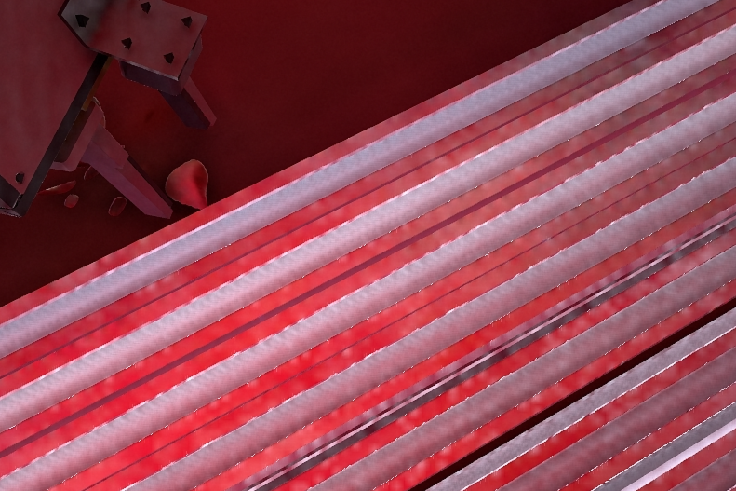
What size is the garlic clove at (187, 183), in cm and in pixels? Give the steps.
Real size ~ 1.9 cm
Opposite edges: (165, 183), (207, 184)
Size in the image = sqrt((207 - 165)**2 + (184 - 183)**2) = 42 px
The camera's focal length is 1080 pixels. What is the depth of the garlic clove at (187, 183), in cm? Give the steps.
Depth = focal length * real size / size in the image = 1080 * 1.9 / 42 = 48.9 cm
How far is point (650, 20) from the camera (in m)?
0.50
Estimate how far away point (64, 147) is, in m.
0.39
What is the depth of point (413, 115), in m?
0.46
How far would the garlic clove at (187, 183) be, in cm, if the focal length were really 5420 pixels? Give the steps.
Depth = focal length * real size / size in the image = 5420 * 1.9 / 42 = 245.2 cm
